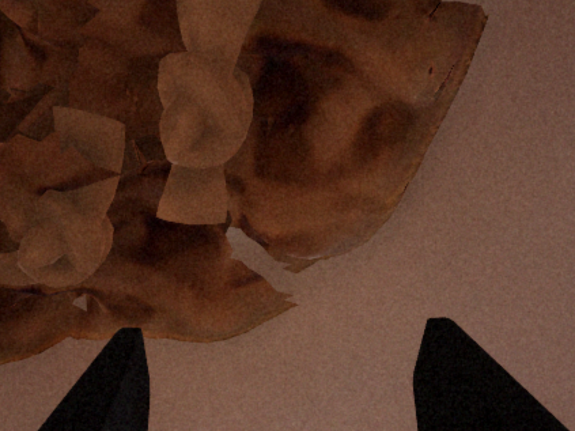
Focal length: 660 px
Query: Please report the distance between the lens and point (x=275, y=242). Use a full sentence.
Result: The photo places point (x=275, y=242) at a depth of 19.1 cm.
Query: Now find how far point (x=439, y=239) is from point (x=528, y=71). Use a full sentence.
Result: A straight line from point (x=528, y=71) to point (x=439, y=239) would be 4.7 cm long.
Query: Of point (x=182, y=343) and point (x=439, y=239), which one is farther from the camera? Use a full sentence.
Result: Of point (x=439, y=239) and point (x=182, y=343), the more distant from the viewpoint is point (x=182, y=343).
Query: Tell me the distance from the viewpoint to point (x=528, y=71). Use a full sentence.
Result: The estimated depth of point (x=528, y=71) from the camera is 15.9 cm.
